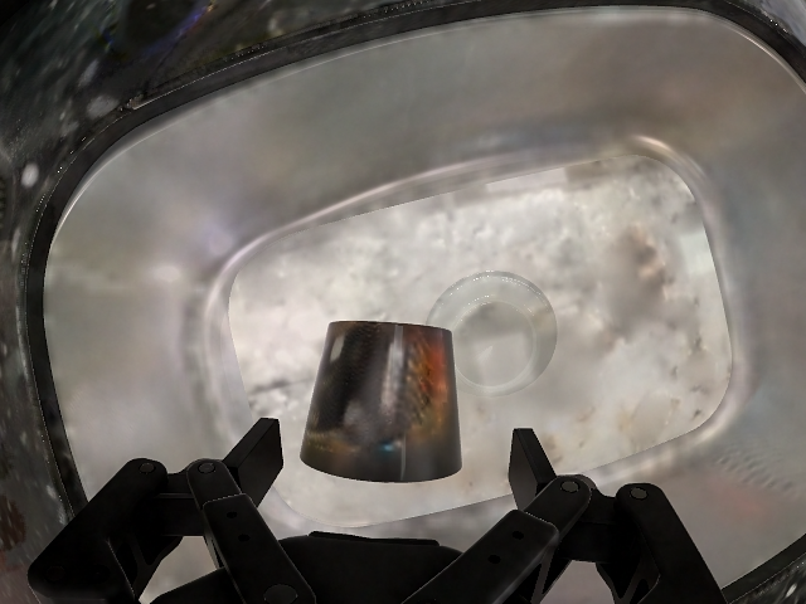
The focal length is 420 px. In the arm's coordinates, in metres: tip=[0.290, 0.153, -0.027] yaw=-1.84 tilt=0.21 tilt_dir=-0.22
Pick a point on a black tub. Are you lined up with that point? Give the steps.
Black tub: pixel (365, 420)
Spot straight below the gripper: (403, 411)
Gap right in the picture ≈ -0.018 m
Gap up in the picture ≈ -0.005 m
Picture right, in the arm's axes = (cos(yaw), sin(yaw)) = (cos(-1.84), sin(-1.84)) = (-0.266, -0.964)
Picture up, in the arm's axes = (-sin(yaw), cos(yaw)) = (0.964, -0.266)
Move = gap right × picture right + gap up × picture up = -0.018 × (-0.266, -0.964) + (-0.005) × (0.964, -0.266) = (0.000, 0.019) m
Goal = tip + move = (0.290, 0.153) + (0.000, 0.019) = (0.290, 0.172) m
Length of the move = √(0.000² + 0.019²) = 0.019 m
Lined up (within 0.02 m)? 0.019 < 0.02, so yes
